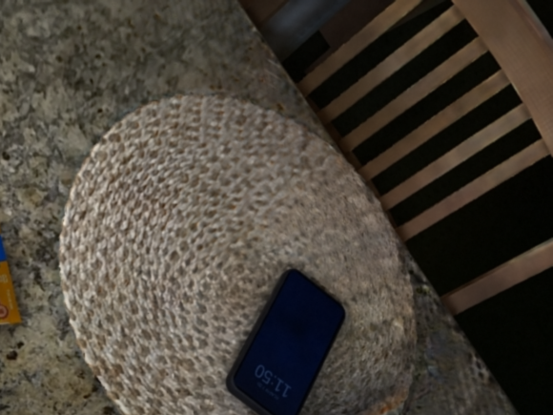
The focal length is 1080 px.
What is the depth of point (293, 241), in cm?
103.0
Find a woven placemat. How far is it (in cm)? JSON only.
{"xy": [137, 280], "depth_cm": 93.5}
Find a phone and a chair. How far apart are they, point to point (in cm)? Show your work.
Phone: at (274, 370), depth ≈ 95.4 cm
Chair: at (494, 19), depth ≈ 119.1 cm
Difference across the image ≈ 45.1 cm
Depth difference = 119.1 - 95.4 = 23.7 cm
Total distance = √(difference across the image² + depth difference²) = √(45.1² + 23.7²) = 50.9 cm
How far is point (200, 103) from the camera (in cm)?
103.4
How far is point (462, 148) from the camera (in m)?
1.283
